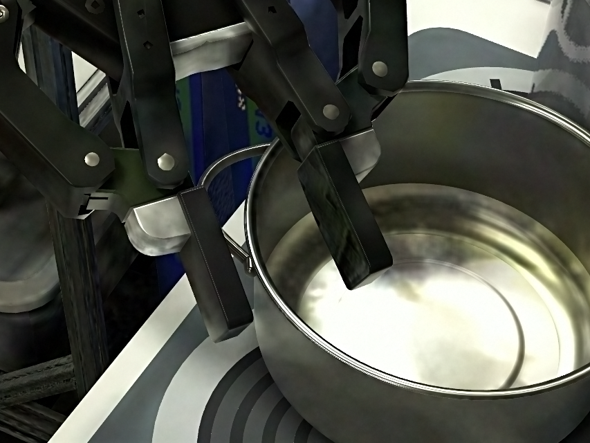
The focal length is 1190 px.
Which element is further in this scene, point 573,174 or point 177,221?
point 573,174

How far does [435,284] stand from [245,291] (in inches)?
2.49

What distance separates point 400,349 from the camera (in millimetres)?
377

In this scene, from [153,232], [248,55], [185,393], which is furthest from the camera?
[185,393]

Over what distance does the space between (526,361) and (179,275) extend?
1266 mm

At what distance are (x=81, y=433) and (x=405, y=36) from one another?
0.492ft

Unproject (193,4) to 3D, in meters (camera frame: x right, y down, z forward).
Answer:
(-0.027, -0.057, 0.314)

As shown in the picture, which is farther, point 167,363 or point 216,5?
point 167,363

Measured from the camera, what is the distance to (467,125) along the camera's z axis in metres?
0.390

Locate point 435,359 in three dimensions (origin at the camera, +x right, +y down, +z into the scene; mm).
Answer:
(44, 44, 375)

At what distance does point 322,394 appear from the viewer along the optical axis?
1.086 ft

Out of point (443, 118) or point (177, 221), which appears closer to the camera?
point (177, 221)

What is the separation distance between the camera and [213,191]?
4.953 feet

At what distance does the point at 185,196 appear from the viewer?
29.9cm

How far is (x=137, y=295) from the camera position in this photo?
2.138m

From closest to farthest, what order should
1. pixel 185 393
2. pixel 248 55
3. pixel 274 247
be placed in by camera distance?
pixel 248 55, pixel 185 393, pixel 274 247

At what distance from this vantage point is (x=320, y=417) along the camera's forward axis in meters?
0.340

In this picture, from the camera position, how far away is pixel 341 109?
0.315 m

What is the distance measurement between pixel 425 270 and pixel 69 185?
15.0cm

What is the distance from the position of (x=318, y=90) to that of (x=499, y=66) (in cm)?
17.7

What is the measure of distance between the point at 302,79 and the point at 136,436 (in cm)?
11.9

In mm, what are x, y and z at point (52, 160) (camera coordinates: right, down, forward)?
(-59, -15, 290)

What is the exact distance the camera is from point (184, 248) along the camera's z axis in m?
0.309
